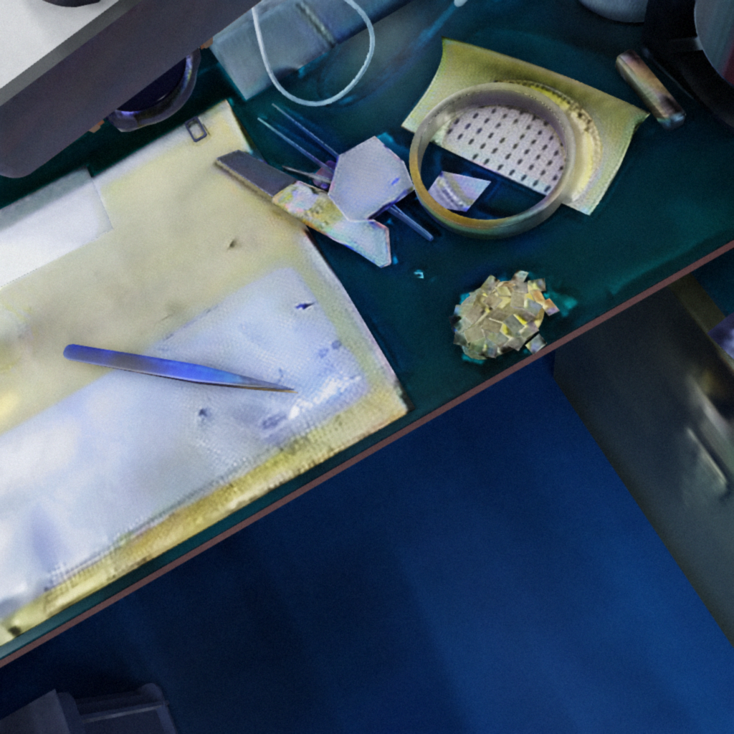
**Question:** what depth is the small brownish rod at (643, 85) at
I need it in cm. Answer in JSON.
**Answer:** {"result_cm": 44.3}

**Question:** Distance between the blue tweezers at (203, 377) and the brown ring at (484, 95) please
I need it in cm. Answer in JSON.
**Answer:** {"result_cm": 21.8}

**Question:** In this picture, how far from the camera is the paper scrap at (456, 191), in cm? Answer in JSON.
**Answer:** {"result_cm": 45.0}

